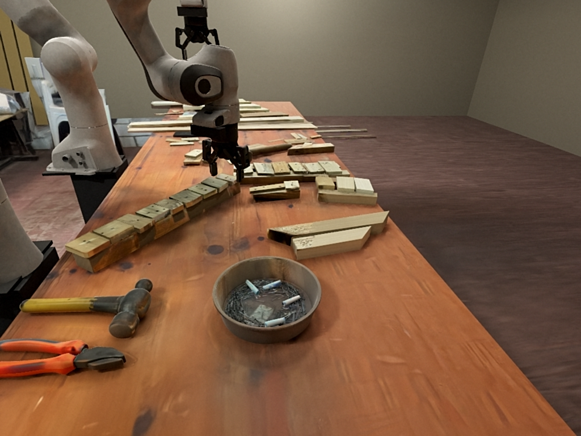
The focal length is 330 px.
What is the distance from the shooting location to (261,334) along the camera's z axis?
484 mm

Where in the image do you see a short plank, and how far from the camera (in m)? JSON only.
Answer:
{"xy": [314, 244], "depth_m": 0.699}

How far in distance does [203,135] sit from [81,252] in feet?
1.26

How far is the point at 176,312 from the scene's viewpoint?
55.7 cm

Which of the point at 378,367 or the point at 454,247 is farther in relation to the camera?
the point at 454,247

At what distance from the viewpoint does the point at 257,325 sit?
0.53 metres

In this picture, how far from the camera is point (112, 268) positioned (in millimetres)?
655

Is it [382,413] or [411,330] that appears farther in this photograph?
[411,330]

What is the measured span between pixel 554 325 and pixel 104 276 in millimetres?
1934

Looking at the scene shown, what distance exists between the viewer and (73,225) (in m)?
2.29

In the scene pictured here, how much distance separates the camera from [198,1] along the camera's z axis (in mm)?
1023

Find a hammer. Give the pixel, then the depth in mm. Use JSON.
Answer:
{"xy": [139, 305], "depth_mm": 525}

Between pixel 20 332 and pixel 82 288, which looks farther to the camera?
pixel 82 288

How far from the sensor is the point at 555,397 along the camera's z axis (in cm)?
126.8

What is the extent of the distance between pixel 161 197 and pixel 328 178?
488 mm

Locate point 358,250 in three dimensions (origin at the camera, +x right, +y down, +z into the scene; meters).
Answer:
(0.152, 0.073, 0.735)

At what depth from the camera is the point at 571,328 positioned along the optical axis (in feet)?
5.17

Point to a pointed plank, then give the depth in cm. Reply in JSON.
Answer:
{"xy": [375, 221], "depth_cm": 78.8}

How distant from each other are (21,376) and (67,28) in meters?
0.96

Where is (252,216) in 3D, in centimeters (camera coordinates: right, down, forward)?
(-9.9, -0.4, 85.6)
